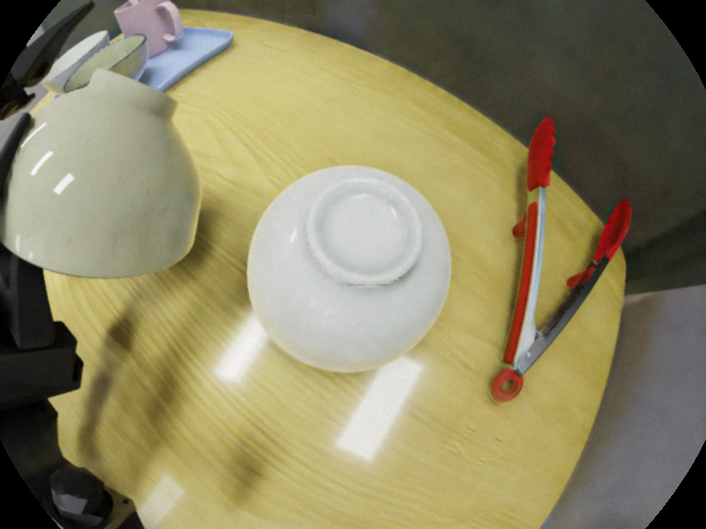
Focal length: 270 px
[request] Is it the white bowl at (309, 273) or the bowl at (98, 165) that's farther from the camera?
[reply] the white bowl
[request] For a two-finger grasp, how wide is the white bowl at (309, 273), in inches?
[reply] 4.1 inches
